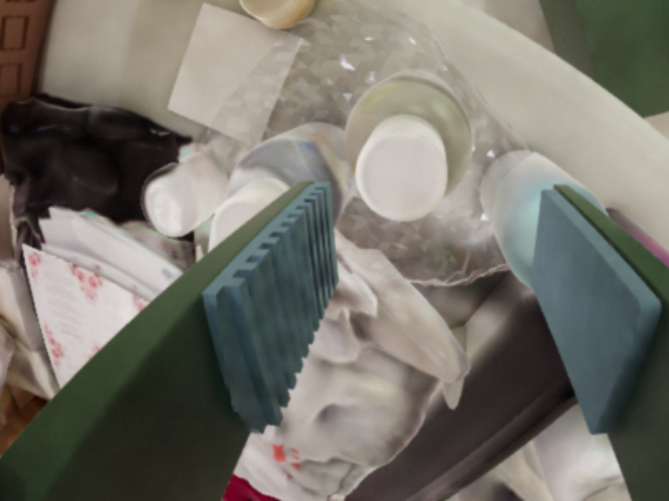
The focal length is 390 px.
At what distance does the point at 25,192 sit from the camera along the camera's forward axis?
0.29m

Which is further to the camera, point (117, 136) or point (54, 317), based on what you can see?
point (54, 317)

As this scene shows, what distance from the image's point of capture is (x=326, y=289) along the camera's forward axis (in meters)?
0.08

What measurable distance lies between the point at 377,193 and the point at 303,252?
60mm

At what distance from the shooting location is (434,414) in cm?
24.8

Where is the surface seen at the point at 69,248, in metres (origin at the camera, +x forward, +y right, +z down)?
(0.273, -0.221, 0.000)

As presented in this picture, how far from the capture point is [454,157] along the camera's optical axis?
14.0cm

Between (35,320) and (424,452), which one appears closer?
(424,452)

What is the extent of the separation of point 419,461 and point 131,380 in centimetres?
24.3

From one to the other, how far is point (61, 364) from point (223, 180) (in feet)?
0.84

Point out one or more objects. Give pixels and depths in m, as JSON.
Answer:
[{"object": "white bottle", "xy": [165, 208], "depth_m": 0.237}]

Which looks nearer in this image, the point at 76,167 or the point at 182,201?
the point at 182,201

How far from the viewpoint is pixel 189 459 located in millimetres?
37

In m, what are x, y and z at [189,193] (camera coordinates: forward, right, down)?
(0.232, -0.092, -0.034)

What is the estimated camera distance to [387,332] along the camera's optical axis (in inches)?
8.42

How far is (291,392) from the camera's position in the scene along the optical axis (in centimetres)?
21.9

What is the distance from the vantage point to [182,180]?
231 millimetres

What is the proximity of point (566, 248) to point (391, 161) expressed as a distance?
2.69 inches
